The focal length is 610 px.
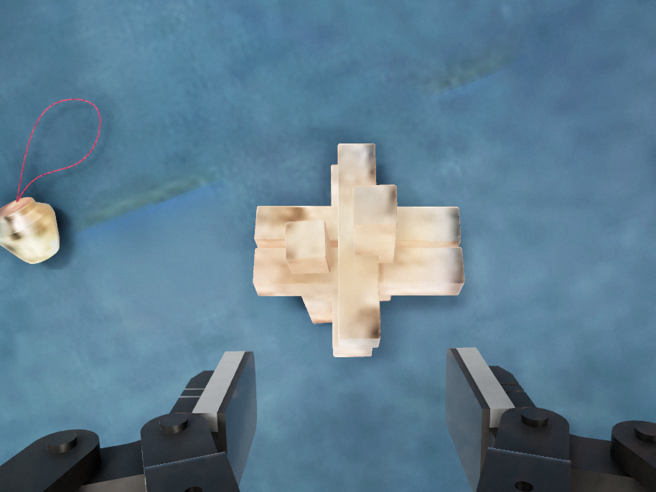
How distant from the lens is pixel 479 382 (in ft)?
0.429

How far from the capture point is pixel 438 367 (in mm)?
262

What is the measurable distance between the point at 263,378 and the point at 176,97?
12.3 centimetres

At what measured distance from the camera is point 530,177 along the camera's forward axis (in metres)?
0.246

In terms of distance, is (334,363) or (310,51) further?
(334,363)

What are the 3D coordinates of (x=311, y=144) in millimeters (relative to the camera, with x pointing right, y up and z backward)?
(-7, 41, -246)

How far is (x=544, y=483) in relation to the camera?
8.3 centimetres

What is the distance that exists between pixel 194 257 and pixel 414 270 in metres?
0.097

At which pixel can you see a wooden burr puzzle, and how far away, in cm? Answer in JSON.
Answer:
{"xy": [340, 257], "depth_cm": 20.5}

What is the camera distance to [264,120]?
24.4 cm

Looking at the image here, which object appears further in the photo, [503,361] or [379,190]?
[503,361]

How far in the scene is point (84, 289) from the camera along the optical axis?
259 millimetres

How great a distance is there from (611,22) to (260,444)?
0.226 m

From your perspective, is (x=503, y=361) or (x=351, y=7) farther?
(x=503, y=361)

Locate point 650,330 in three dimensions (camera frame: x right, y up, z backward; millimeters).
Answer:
(137, -36, -257)

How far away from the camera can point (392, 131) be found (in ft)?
0.800

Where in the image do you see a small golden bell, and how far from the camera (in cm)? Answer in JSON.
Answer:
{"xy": [33, 231], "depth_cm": 23.4}

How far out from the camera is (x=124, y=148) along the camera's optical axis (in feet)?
0.813

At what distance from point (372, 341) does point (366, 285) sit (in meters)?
0.018
